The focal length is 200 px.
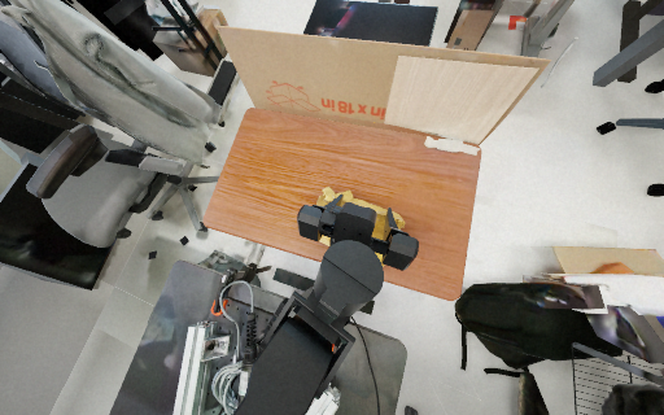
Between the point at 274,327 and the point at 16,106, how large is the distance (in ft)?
4.44

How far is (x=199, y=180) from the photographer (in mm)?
1214

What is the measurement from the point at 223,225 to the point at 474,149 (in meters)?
0.60

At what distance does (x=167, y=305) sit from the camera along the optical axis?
0.49m

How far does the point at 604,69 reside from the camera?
113.4 centimetres

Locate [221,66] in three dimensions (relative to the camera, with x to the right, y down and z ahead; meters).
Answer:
(-0.837, -1.063, 1.476)

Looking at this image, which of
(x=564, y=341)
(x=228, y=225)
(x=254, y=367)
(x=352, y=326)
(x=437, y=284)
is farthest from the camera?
(x=564, y=341)

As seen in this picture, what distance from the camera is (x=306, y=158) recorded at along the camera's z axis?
0.48 meters

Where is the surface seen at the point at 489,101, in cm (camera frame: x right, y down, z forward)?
(29.0, -19.4, 35.9)

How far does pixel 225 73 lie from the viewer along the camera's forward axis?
145.6 cm

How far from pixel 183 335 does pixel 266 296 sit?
0.22m

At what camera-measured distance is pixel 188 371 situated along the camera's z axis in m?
0.40

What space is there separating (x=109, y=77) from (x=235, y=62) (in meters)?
0.52

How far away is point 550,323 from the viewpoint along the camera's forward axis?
855 millimetres

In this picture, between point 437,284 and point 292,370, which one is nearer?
point 292,370

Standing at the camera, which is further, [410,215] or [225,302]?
[225,302]

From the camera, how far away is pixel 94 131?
1.938ft
